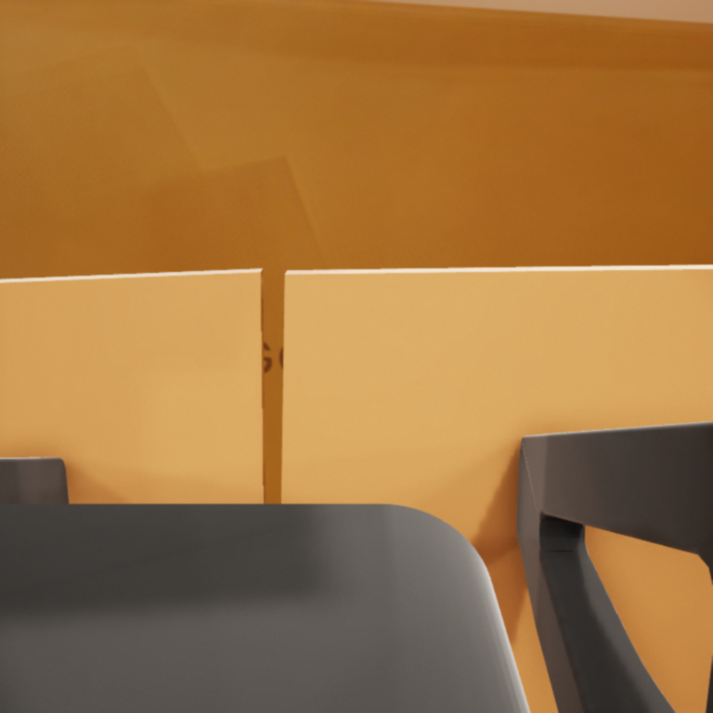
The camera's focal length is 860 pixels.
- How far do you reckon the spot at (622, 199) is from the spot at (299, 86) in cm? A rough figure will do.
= 26
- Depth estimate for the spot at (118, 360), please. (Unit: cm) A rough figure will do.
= 12
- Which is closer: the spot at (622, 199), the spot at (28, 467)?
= spot at (28, 467)
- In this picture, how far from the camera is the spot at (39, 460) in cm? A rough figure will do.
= 11
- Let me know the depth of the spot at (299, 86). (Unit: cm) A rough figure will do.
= 66
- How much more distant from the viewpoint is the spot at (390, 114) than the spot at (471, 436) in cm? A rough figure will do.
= 54
